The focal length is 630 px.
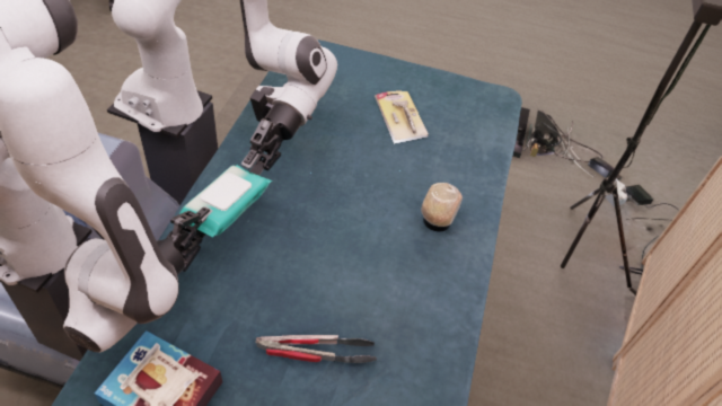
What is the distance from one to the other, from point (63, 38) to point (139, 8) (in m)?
0.487

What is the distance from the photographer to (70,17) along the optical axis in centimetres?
81.3

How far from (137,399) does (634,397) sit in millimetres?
1339

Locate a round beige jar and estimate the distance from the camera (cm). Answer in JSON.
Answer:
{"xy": [438, 197], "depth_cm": 137.1}

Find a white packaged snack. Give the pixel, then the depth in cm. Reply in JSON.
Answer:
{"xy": [166, 389], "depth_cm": 106.5}

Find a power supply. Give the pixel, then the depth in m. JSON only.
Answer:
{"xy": [642, 197], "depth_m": 2.577}

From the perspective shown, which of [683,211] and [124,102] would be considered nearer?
[124,102]

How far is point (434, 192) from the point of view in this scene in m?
1.381

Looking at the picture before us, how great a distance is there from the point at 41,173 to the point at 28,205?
15.72 inches

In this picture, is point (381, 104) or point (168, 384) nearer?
point (168, 384)

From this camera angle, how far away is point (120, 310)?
952 millimetres

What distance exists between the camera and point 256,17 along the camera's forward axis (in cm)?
134.3

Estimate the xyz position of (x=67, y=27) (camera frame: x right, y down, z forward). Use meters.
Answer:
(-0.382, -0.228, 0.813)

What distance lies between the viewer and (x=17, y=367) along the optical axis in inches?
67.08

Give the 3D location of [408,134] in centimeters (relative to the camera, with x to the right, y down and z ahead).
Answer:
(12.5, -17.8, 162.9)

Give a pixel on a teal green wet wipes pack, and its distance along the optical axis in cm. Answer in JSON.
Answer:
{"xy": [234, 196], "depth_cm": 126.8}

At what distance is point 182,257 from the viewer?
114.2 centimetres

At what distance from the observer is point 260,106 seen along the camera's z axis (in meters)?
1.396

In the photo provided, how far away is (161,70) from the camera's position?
4.784ft

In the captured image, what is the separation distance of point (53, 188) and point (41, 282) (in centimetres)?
52.3

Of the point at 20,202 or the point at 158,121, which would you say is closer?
the point at 20,202

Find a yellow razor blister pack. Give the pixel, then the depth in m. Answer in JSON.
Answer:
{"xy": [401, 123], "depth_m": 1.655}
